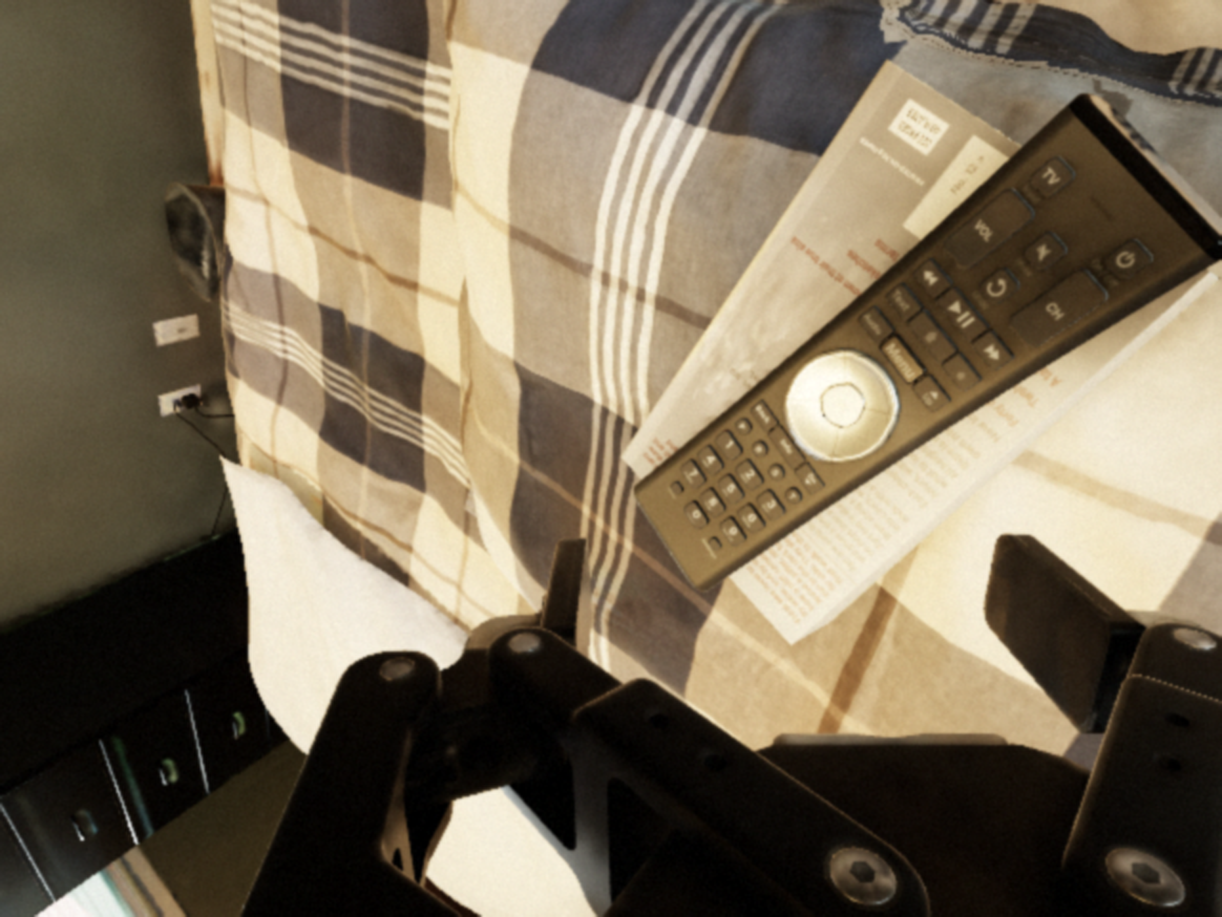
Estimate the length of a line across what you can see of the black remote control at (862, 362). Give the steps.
Real size ≈ 18.3 cm
Endpoints: (639, 507), (1169, 164)
Size in pixels = √((1169 − 639)² + (507 − 164)²) = 631 px
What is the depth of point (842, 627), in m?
0.310
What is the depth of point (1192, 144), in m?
0.221
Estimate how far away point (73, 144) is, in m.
1.552
